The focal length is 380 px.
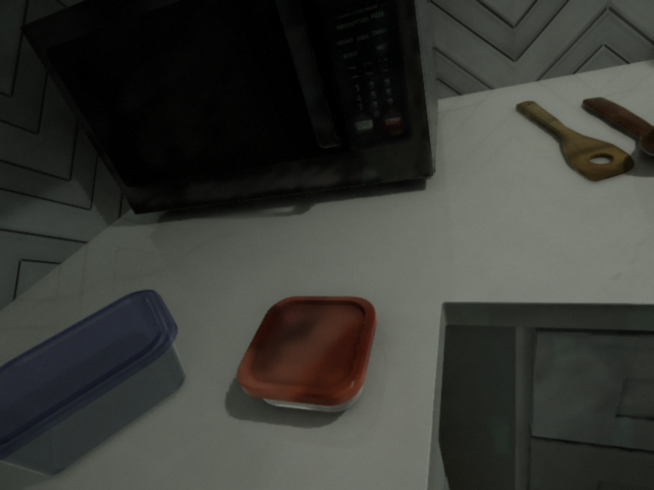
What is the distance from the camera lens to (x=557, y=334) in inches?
13.93

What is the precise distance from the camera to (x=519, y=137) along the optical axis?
58.4 centimetres

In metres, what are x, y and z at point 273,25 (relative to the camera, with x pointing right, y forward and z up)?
(-0.062, 0.447, 0.258)

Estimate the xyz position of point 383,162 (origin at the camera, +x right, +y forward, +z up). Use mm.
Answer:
(77, 517, 111)

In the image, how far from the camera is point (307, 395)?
266mm

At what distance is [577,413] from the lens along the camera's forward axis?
1.348 ft

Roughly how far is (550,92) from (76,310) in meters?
0.858

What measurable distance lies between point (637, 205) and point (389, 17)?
324mm

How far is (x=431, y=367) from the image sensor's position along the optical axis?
0.298m

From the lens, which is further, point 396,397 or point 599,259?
point 599,259

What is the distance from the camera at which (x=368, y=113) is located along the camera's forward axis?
0.482 metres

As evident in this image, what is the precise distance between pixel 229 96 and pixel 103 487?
446mm

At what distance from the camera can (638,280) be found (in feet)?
1.026

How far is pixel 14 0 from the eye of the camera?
0.612 m

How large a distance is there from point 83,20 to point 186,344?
17.52 inches

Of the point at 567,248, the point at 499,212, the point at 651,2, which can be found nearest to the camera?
the point at 567,248

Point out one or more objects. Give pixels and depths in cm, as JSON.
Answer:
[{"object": "light wooden spatula", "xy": [576, 157], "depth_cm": 47.9}, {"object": "brown wooden ladle", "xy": [601, 106], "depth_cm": 56.8}]

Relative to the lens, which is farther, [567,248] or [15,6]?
[15,6]
